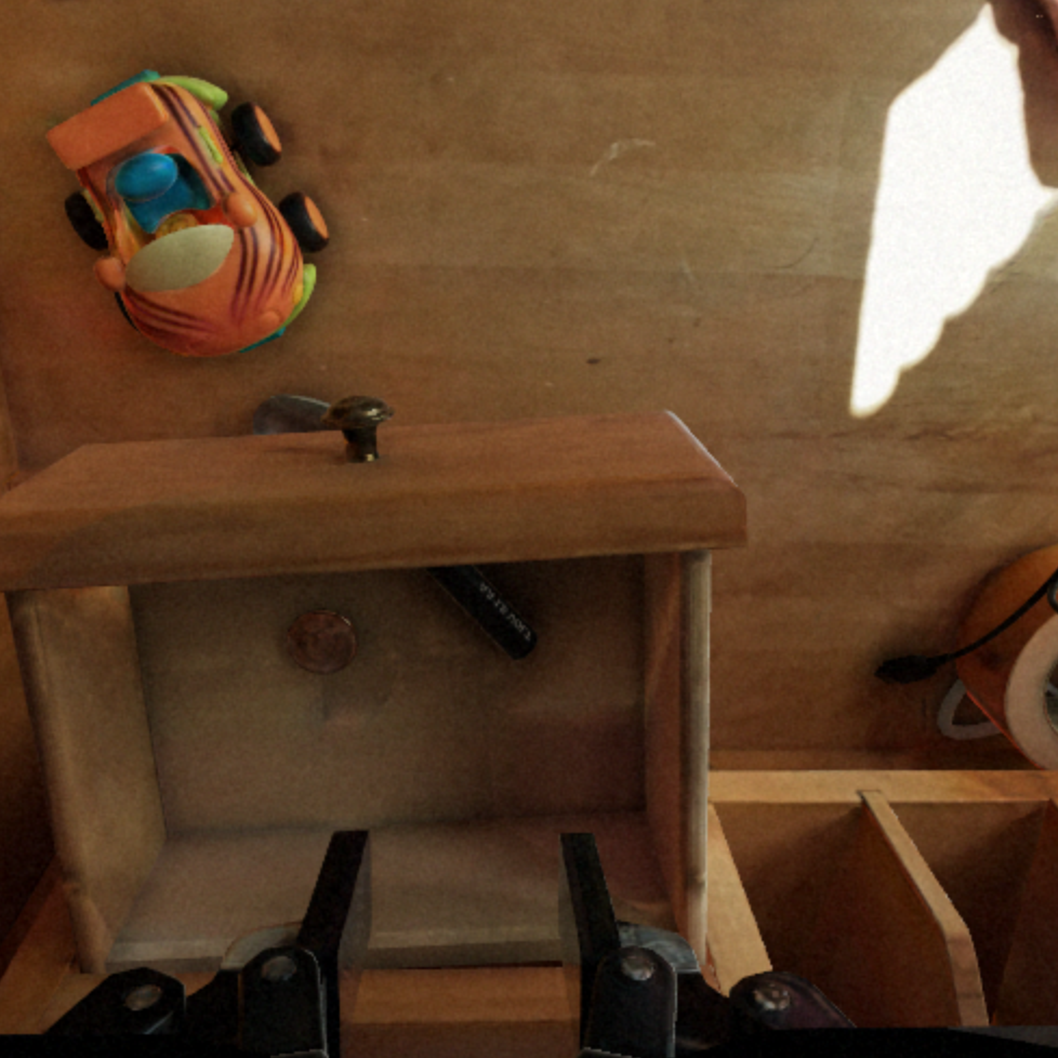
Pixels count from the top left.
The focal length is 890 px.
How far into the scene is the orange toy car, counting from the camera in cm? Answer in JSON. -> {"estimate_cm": 37.1}
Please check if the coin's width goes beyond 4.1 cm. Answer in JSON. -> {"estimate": false}
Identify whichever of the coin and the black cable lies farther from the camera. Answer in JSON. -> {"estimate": "black cable"}
